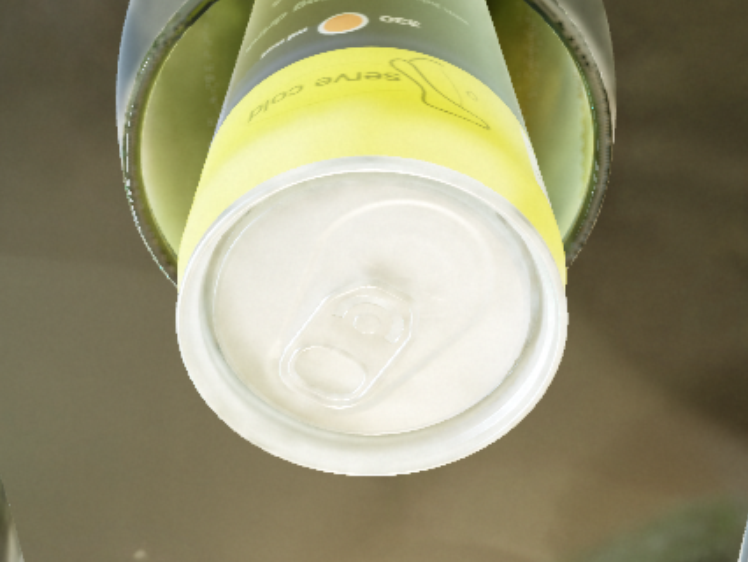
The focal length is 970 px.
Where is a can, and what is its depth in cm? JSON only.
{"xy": [417, 346], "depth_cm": 13.9}
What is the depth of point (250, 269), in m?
0.133
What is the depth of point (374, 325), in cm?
13.5
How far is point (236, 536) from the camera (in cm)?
38.1
